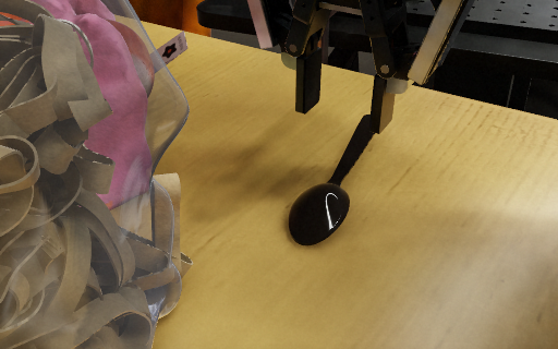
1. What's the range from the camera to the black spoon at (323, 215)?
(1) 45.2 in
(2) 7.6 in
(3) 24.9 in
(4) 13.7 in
(4) 13.7 in
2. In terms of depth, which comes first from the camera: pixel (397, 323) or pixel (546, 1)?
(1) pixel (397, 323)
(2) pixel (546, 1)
(1) pixel (397, 323)
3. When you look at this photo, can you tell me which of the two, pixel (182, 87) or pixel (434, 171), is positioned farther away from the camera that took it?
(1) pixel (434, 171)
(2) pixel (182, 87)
(2) pixel (182, 87)
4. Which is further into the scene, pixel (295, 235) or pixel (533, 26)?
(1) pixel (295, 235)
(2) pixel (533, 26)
(2) pixel (533, 26)
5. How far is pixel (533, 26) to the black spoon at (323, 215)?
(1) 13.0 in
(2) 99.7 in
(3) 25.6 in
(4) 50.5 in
(1) 13.0 in
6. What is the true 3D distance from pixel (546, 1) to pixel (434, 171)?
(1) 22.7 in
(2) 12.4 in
(2) 12.4 in
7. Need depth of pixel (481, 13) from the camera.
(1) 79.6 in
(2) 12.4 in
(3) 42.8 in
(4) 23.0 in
(4) 23.0 in
